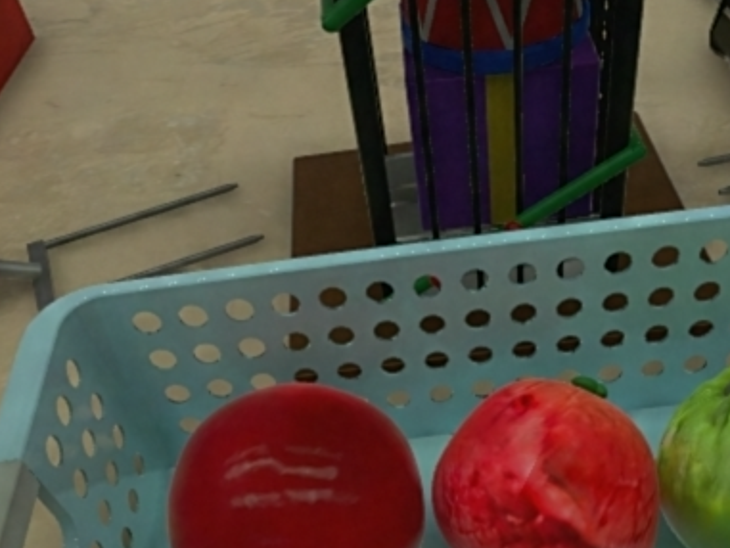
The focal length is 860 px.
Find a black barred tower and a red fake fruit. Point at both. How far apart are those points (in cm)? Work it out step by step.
Black barred tower: at (324, 211), depth ≈ 39.9 cm
Red fake fruit: at (589, 479), depth ≈ 22.0 cm
Offset in the image plane ≈ 13.6 cm
Depth offset = 39.9 - 22.0 = 17.9 cm
Distance = √(offset in the image plane² + depth offset²) = √(13.6² + 17.9²) = 22.5 cm
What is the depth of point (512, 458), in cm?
22.5
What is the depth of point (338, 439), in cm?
22.9
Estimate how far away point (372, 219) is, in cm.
31.6
